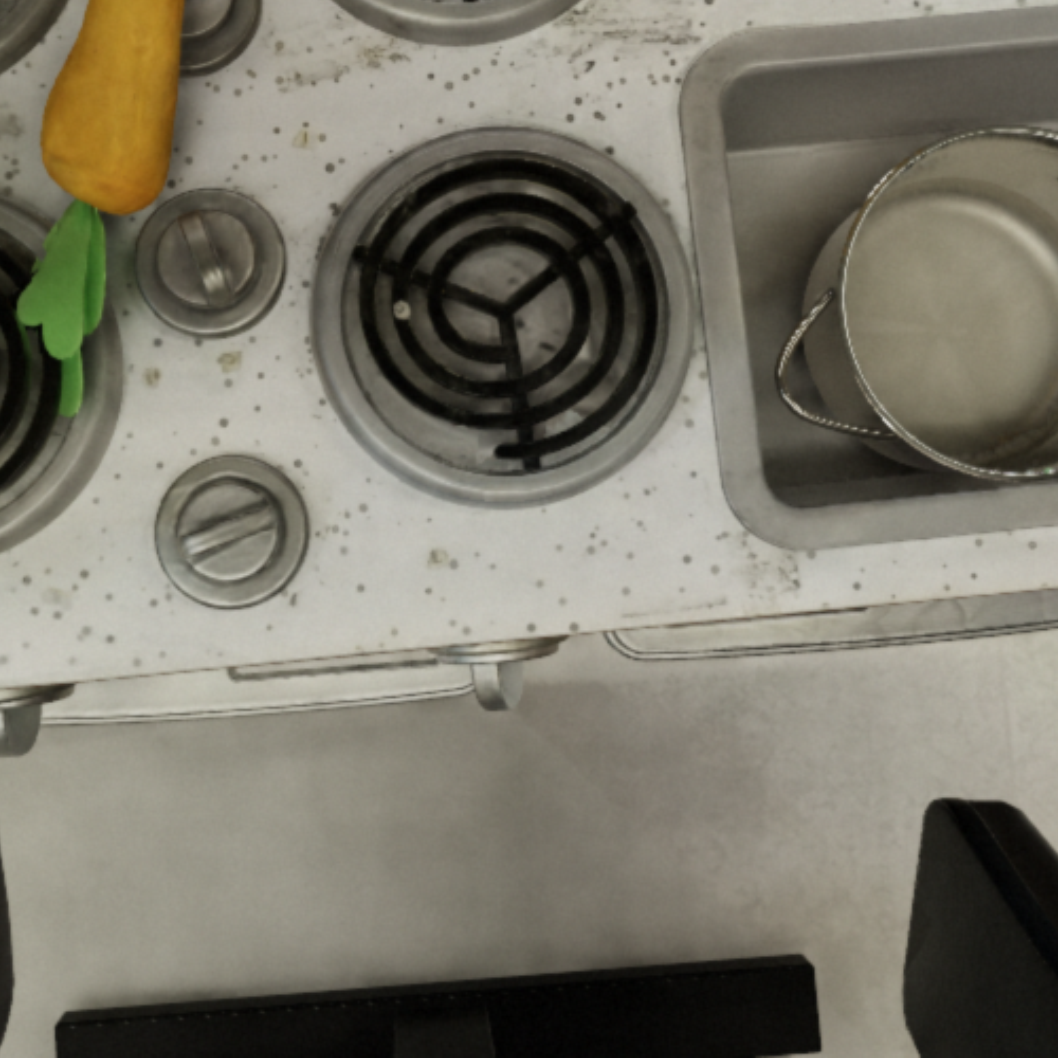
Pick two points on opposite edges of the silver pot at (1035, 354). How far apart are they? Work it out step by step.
Physical size: about 13.1 cm
Endpoints: (946, 471), (1054, 131)
Size in the image = sqrt((1054 - 946)^2 + (471 - 131)^2) = 357 px
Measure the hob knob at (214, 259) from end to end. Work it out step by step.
Physical size: about 3.6 cm
Endpoints: (154, 259), (258, 259)
Size in the image = 258 - 154 = 104 px
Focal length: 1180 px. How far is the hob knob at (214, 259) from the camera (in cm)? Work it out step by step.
Distance from the camera = focal length * physical size / size in the image = 1180 * 3.6 / 104 = 40.8 cm
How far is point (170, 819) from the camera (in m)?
0.962
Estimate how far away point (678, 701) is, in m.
0.971
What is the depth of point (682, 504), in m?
0.414
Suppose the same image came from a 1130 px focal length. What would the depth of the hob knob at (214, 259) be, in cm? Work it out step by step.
Distance from the camera = focal length * physical size / size in the image = 1130 * 3.6 / 104 = 39.1 cm
